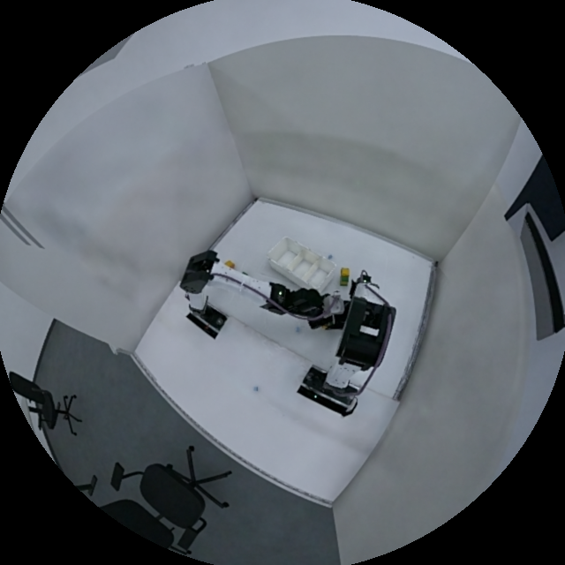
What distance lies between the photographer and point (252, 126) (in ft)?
2.594

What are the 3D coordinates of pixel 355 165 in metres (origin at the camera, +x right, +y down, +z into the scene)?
(0.318, -0.510, 0.731)

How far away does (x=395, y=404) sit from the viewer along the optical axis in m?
0.578

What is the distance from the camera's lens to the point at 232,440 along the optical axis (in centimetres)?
59.6

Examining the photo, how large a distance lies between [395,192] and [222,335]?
38.81 inches

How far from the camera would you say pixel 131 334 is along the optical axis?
790mm

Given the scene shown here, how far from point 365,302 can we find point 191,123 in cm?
100.8

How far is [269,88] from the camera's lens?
1.852 ft

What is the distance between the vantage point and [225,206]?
111.1 cm

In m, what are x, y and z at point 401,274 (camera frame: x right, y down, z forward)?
(0.564, -0.040, 0.836)

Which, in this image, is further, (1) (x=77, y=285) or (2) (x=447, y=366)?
(1) (x=77, y=285)

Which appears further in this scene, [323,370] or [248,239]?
[248,239]

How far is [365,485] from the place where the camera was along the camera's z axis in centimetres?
36.2

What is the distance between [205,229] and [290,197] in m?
0.537

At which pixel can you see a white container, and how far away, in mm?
(286, 259), 962 mm

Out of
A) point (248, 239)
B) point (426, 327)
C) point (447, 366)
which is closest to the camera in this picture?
point (447, 366)

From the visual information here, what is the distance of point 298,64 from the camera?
0.423 m

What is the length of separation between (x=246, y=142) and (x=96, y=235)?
0.869 metres
